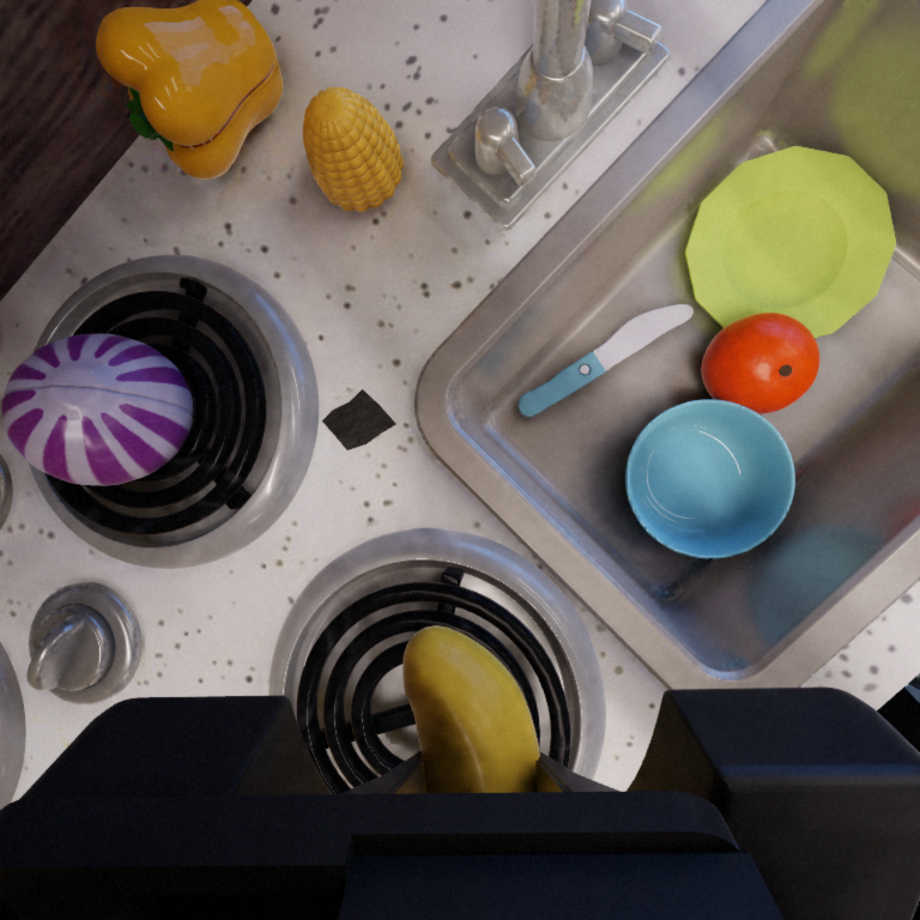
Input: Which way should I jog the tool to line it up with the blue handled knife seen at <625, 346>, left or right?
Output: right
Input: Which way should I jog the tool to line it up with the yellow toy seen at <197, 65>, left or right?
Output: left
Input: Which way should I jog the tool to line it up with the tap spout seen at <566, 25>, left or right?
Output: right
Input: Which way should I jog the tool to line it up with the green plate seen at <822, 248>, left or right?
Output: right
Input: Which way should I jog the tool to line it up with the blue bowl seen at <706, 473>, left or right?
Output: right
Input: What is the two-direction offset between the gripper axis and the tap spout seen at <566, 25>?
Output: right by 2.7 cm, then up by 21.5 cm
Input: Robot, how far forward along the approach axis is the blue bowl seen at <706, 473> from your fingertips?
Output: ~13.1 cm
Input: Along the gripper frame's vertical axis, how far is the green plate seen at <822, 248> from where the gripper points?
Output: up by 16.4 cm
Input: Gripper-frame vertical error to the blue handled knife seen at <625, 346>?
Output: up by 11.4 cm
